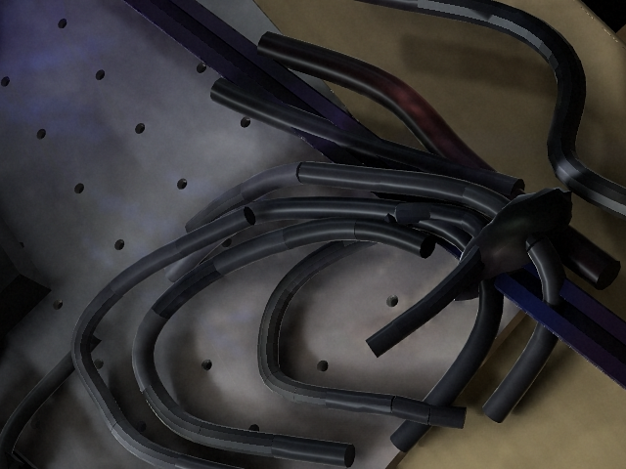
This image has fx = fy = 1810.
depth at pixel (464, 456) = 72.2 cm
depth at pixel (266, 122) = 78.6 cm
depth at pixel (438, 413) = 71.6 cm
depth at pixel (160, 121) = 83.9 cm
